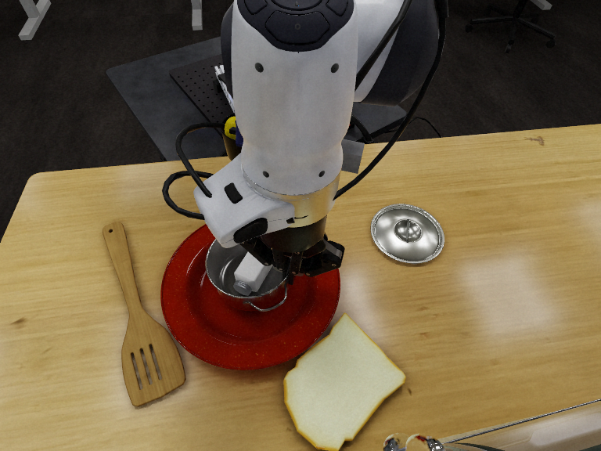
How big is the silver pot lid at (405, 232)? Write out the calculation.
Physical span ~ 12.1 cm
Edges: (373, 216), (441, 250)
Apparent span = sqrt((441 - 373)**2 + (250 - 216)**2) = 76 px
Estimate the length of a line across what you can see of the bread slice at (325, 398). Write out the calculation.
Physical span ~ 14.3 cm
Edges: (295, 429), (378, 346)
Apparent span = sqrt((378 - 295)**2 + (429 - 346)**2) = 117 px
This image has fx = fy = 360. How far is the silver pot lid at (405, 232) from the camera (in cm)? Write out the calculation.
Distance from the camera = focal length * physical span / apparent span = 360 * 12.1 / 76 = 57.3 cm
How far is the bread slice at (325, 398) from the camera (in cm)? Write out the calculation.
Distance from the camera = focal length * physical span / apparent span = 360 * 14.3 / 117 = 44.0 cm
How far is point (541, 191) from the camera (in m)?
0.671
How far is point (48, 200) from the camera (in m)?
0.632
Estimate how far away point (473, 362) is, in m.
0.482
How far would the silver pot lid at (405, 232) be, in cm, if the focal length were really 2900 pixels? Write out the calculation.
Distance from the camera = focal length * physical span / apparent span = 2900 * 12.1 / 76 = 461.7 cm
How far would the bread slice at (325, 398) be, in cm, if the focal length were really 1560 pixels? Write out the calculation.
Distance from the camera = focal length * physical span / apparent span = 1560 * 14.3 / 117 = 190.7 cm
